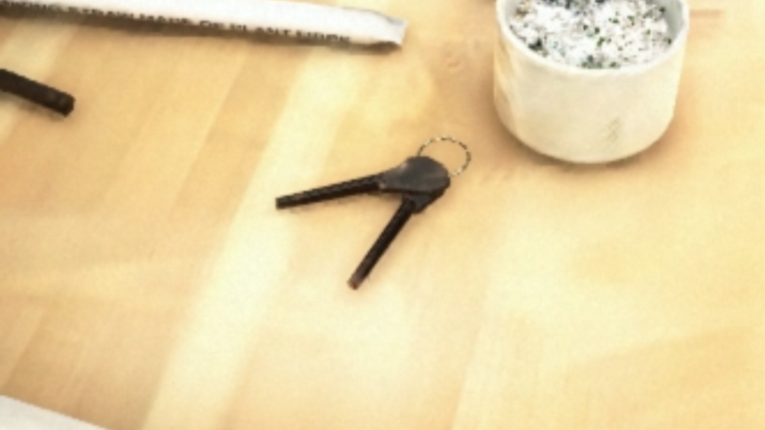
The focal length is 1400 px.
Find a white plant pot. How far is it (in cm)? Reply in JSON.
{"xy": [554, 47], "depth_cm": 58.4}
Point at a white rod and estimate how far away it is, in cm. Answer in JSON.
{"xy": [366, 28], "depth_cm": 62.4}
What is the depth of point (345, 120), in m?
0.60
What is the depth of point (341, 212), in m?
0.56
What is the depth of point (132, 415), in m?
0.48
